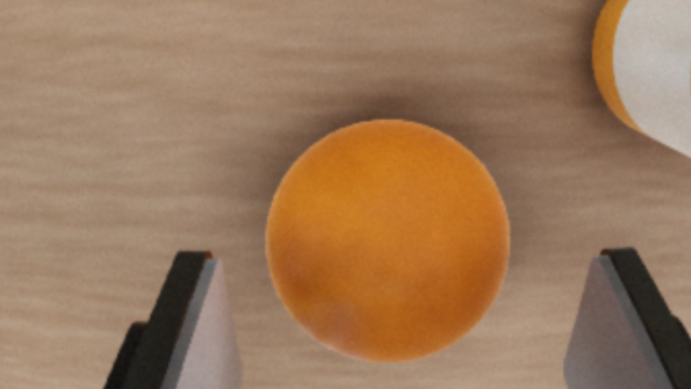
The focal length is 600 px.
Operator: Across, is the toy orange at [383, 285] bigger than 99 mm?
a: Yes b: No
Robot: b
